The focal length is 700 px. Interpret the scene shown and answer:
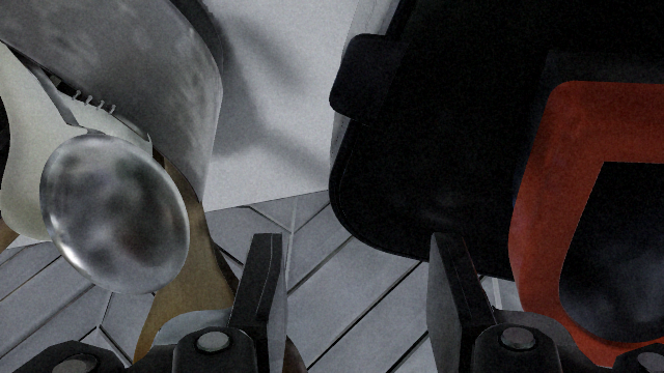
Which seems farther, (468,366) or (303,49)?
(303,49)

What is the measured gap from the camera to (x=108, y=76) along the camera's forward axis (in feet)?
1.139

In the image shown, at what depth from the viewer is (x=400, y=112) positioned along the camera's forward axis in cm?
21.0

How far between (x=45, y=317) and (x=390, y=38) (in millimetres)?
465

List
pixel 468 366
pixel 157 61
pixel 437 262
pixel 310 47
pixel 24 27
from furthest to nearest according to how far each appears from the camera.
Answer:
pixel 310 47, pixel 157 61, pixel 24 27, pixel 437 262, pixel 468 366

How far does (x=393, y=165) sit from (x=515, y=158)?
0.038 meters

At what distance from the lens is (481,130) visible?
0.213 metres

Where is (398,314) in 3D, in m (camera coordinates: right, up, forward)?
(0.044, -0.085, 0.466)

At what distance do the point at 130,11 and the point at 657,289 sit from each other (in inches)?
11.77

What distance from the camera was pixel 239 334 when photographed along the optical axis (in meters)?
0.105

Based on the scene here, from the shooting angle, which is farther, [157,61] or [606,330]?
[157,61]

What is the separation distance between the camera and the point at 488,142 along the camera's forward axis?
0.710 ft

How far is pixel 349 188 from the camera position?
0.232 meters

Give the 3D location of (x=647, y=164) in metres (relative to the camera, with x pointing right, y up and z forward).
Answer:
(0.099, 0.007, 0.221)

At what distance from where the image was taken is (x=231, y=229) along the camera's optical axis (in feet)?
1.892

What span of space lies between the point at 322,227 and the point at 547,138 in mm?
379

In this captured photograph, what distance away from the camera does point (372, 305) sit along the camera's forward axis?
47.8 cm

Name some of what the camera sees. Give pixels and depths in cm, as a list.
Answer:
- steel serving spoon (106, 183): 26.0 cm
